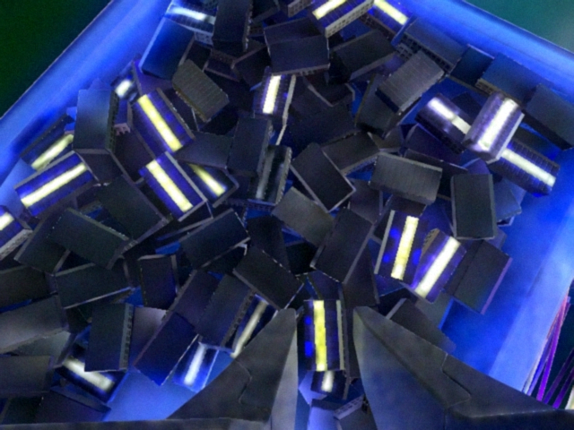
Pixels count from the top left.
camera to the surface at <43, 228> distance pls
Report lengths in meters.
Approx. 0.120 m.
distance camera the loose connector housing near <317, 334>
Report lengths in meters.
Approx. 0.114 m.
how far is it the surface at <349, 159> to the loose connector housing near <317, 334>
Report lengths in meters.
Approx. 0.061 m.
Quick one: depth of the surface at <316, 417>? Report lengths in meters.
Approx. 0.115 m.
